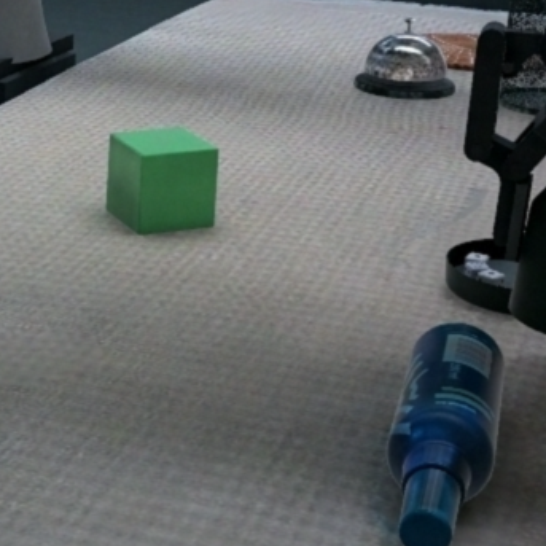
[request] the green cube block, width
Answer in mm. Number only.
[reply] 70
[request] Report the depth value at the blue bottle at pixel (x=456, y=382). Answer in mm. Number only.
[reply] 558
[request] I need to know which of the silver call bell and the green cube block is farther from the camera.
[reply] silver call bell
